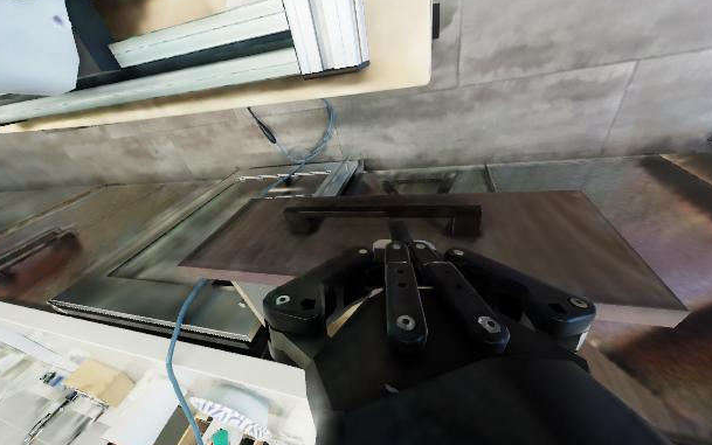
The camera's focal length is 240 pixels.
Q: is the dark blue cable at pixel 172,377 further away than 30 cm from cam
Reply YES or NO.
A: YES.
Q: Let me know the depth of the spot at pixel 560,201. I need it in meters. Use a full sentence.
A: From the lens, the spot at pixel 560,201 is about 0.256 m away.
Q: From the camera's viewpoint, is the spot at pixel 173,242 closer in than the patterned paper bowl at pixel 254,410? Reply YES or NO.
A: NO.
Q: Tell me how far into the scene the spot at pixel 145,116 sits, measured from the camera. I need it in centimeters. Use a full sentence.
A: Seen from the camera, the spot at pixel 145,116 lies at a depth of 27.0 cm.
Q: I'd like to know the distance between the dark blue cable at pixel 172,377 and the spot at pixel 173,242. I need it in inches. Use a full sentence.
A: Measured point to point, the dark blue cable at pixel 172,377 and the spot at pixel 173,242 are 16.2 in apart.
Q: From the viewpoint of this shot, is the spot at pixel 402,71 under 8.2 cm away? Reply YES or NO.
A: NO.
